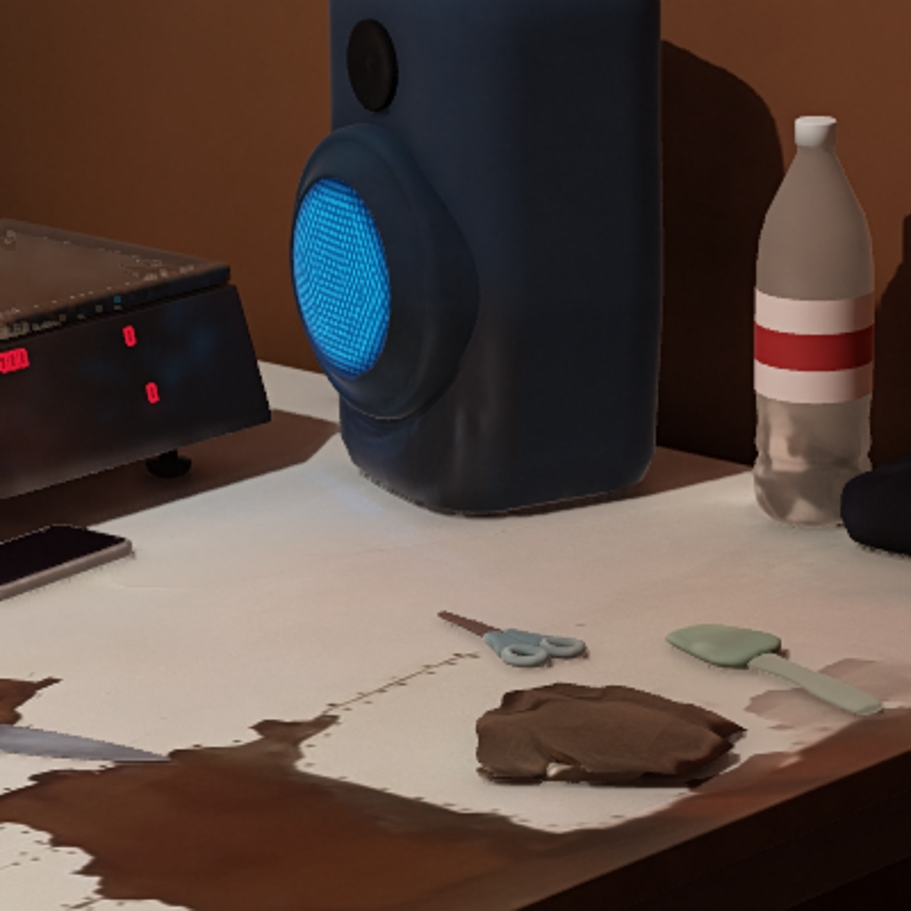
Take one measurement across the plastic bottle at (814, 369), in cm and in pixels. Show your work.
Physical size ≈ 30.2 cm
Opposite edges: (814, 116), (814, 526)
Apparent size = 526 - 116 = 410 px
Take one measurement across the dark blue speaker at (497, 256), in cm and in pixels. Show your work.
Physical size ≈ 28.1 cm
Opposite edges: (289, 256), (662, 256)
Apparent size = 662 - 289 = 373 px
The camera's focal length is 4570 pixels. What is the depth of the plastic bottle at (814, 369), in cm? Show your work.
Distance from the camera = focal length × physical size / apparent size = 4570 × 30.2 / 410 = 336.6 cm
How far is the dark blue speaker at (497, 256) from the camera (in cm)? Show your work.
Distance from the camera = focal length × physical size / apparent size = 4570 × 28.1 / 373 = 344.3 cm
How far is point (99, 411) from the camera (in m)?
3.365
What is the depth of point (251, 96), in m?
3.823
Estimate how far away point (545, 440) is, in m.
3.380
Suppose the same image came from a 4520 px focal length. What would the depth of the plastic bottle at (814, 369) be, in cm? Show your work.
Distance from the camera = focal length × physical size / apparent size = 4520 × 30.2 / 410 = 332.9 cm
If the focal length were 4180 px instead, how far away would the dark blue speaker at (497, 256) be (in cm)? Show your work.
Distance from the camera = focal length × physical size / apparent size = 4180 × 28.1 / 373 = 314.9 cm
